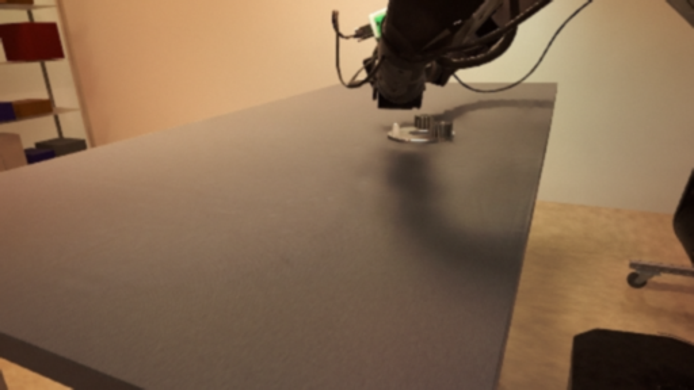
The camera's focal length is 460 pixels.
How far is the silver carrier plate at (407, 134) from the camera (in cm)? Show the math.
Real span ≈ 11.7 cm
Opposite edges: (390, 131), (447, 140)
Apparent span = sqrt((447 - 390)^2 + (140 - 131)^2) = 58 px
Distance from the camera = focal length * real span / apparent span = 460 * 11.7 / 58 = 92.8 cm
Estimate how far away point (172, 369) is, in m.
0.310
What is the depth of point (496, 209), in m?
0.558
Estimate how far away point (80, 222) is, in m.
0.573
